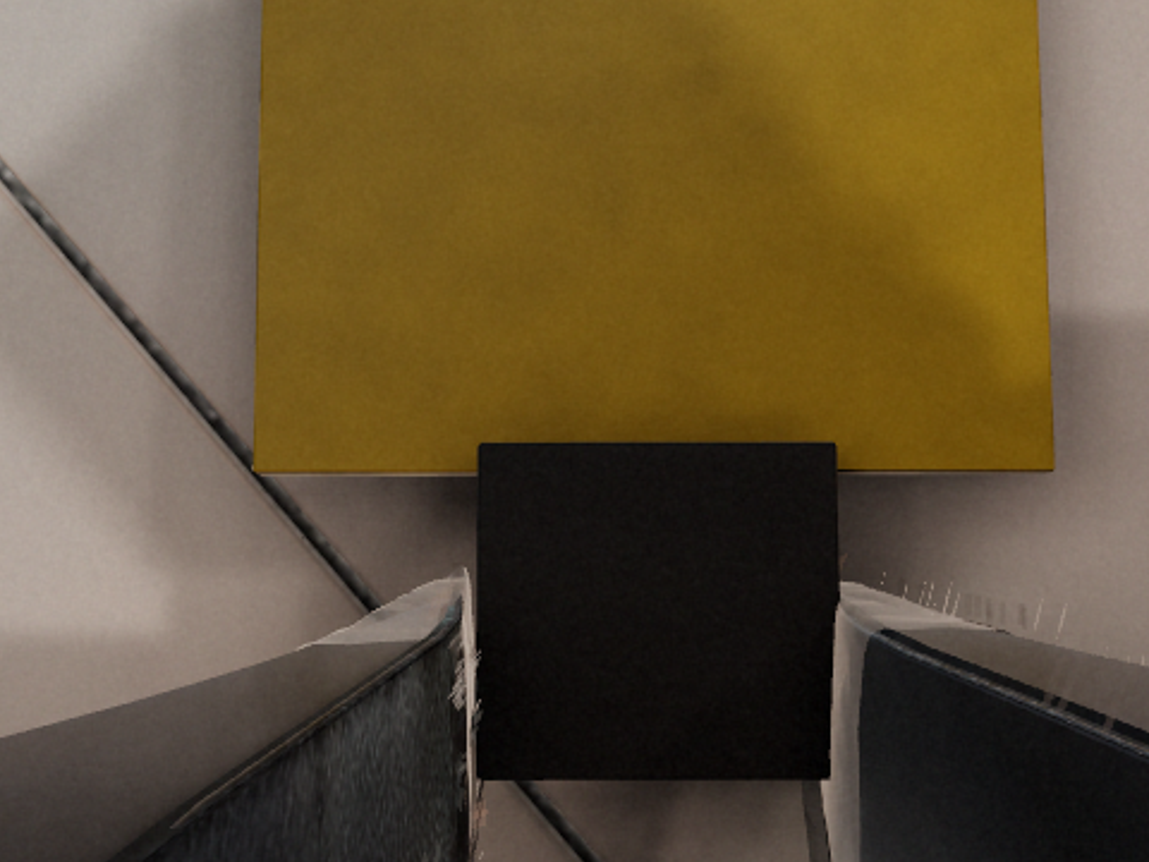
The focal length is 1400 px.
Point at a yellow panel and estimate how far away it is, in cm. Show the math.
Pixel: (774, 37)
Opposite edges: (258, 203), (1046, 203)
Size in pixels = 1046 - 258 = 788 px
Physical size ≈ 6.0 cm
Depth = focal length * physical size / size in pixels = 1400 * 6.0 / 788 = 10.7 cm
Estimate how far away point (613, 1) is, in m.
0.11
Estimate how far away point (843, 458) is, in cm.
10.4
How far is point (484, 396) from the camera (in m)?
0.10
